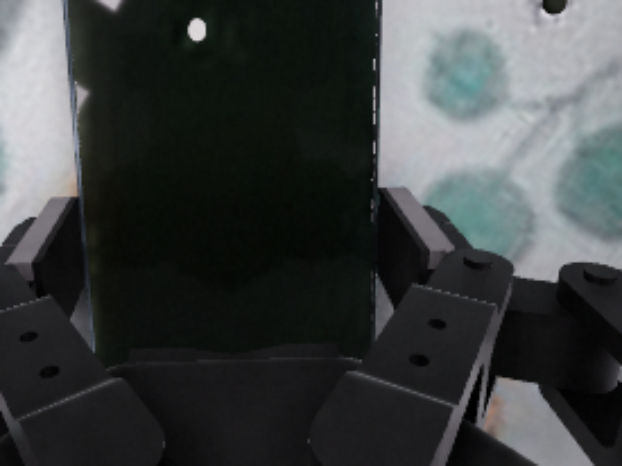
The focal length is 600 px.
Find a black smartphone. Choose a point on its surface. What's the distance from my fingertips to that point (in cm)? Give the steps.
Where the fingertips would meet: pixel (228, 224), depth ≈ 15.5 cm
Black smartphone: pixel (286, 14), depth ≈ 13.7 cm
Forward = object depth − fingertip depth = 13.7 − 15.5 = -1.8 cm
Right of the fingertips ≈ 1.3 cm
Down from the fingertips ≈ -4.9 cm
Straight-line distance = √(forward² + right² + down²) = √((-1.8)² + 1.3² + (-4.9)²) = 5.4 cm
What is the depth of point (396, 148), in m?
0.152
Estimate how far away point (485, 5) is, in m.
0.145
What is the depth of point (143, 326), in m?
0.152
